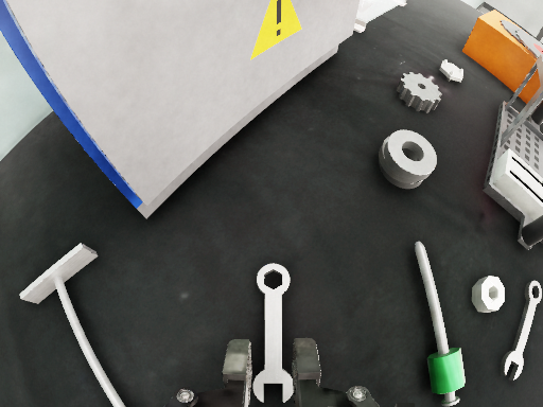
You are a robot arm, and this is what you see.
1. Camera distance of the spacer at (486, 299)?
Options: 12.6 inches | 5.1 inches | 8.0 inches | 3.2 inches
5.1 inches
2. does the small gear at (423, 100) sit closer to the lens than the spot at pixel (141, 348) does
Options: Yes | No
No
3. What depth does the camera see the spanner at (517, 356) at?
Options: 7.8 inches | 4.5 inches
4.5 inches
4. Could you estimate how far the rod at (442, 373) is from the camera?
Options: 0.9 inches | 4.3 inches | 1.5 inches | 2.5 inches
4.3 inches
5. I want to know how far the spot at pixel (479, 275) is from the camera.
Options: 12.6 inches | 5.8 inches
5.8 inches
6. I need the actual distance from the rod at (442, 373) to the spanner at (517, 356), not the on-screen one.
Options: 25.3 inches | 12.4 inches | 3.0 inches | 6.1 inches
3.0 inches
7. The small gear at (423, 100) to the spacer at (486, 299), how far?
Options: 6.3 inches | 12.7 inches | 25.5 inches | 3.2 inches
6.3 inches
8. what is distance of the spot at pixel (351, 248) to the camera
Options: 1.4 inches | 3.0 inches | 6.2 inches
6.2 inches
